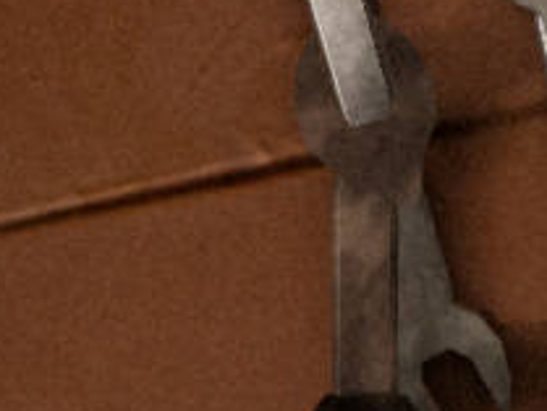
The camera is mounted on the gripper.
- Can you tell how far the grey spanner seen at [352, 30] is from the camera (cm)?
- 19.9 centimeters
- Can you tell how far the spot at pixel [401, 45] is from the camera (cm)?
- 16.4 centimeters
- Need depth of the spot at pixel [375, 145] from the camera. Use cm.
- 16.8 centimeters
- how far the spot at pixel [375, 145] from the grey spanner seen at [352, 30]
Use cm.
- 4.5 centimeters
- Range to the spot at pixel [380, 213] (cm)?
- 17.0 centimeters
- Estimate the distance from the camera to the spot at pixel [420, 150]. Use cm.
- 16.7 centimeters
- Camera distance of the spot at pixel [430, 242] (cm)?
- 20.5 centimeters
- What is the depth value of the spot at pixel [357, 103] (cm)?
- 20.2 centimeters
